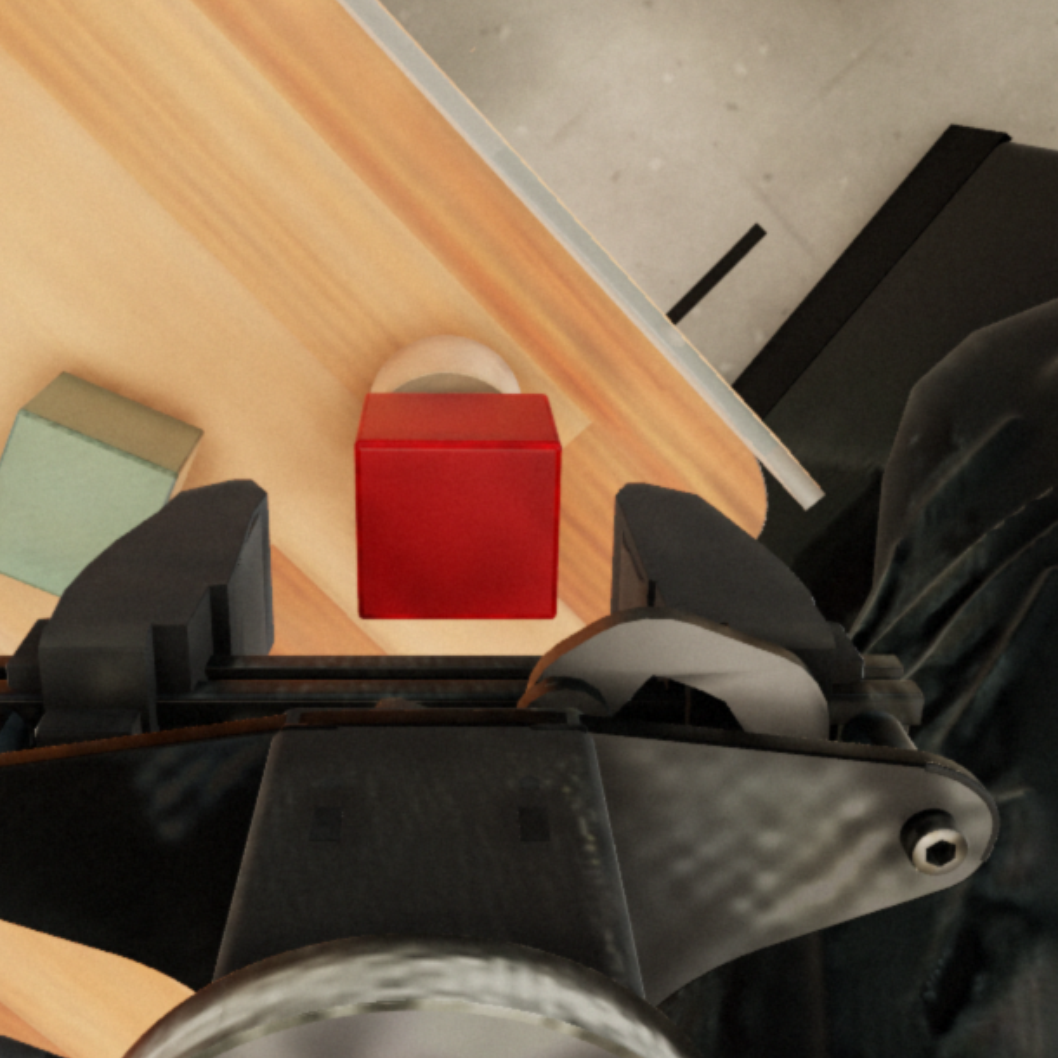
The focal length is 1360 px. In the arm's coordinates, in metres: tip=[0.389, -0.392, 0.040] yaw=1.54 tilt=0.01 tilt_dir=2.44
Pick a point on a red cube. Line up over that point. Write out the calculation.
Red cube: pixel (455, 514)
Spot straight below the gripper: (439, 519)
Error right in the picture ≈ 0.003 m
Error up in the picture ≈ 0.001 m
Picture right, in the arm's axes = (cos(yaw), sin(yaw)) = (cos(1.54), sin(1.54)) = (0.031, 1.000)
Picture up, in the arm's axes = (-sin(yaw), cos(yaw)) = (-1.000, 0.031)
Move = error right × picture right + error up × picture up = 0.003 × (0.031, 1.000) + 0.001 × (-1.000, 0.031) = (-0.001, 0.003) m
New position = tip + move = (0.389, -0.392) + (-0.001, 0.003) = (0.388, -0.389) m
Length of the move = √((-0.001)² + 0.003²) = 0.003 m
Lined up before the move (within 0.02 m)? 0.003 < 0.02, so yes
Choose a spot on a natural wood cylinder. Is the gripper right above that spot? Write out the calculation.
Natural wood cylinder: pixel (457, 361)
Spot straight below the gripper: (439, 519)
Error right in the picture ≈ 0.004 m
Error up in the picture ≈ 0.016 m
Picture right, in the arm's axes = (cos(yaw), sin(yaw)) = (cos(1.54), sin(1.54)) = (0.031, 1.000)
Picture up, in the arm's axes = (-sin(yaw), cos(yaw)) = (-1.000, 0.031)
Move = error right × picture right + error up × picture up = 0.004 × (0.031, 1.000) + 0.016 × (-1.000, 0.031) = (-0.016, 0.004) m
New position = tip + move = (0.389, -0.392) + (-0.016, 0.004) = (0.373, -0.388) m
Length of the move = √((-0.016)² + 0.004²) = 0.016 m
Lined up (within 0.02 m)? 0.016 < 0.02, so yes
